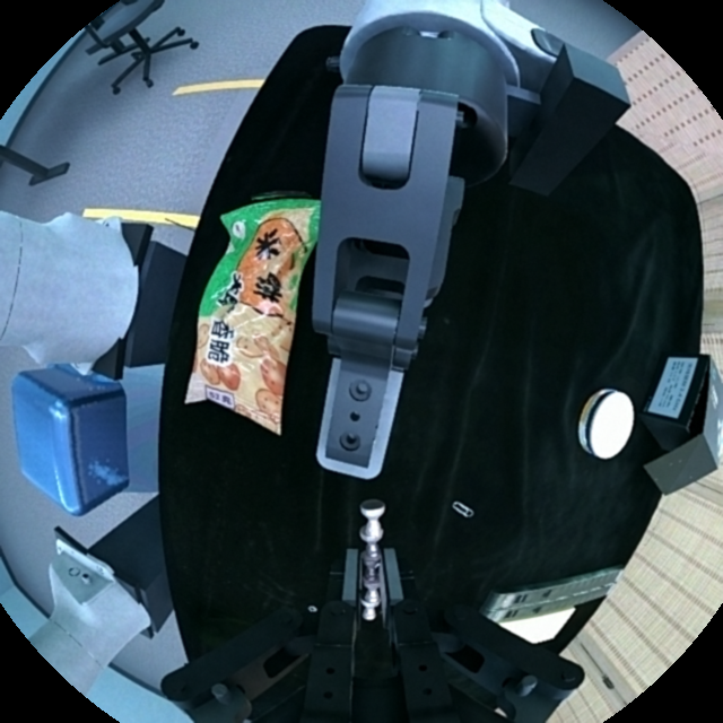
Q: distance gripper fingertips→the dark grey box at 686,430? I need it in centimeters. Answer in JSON.
A: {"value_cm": 35.5}
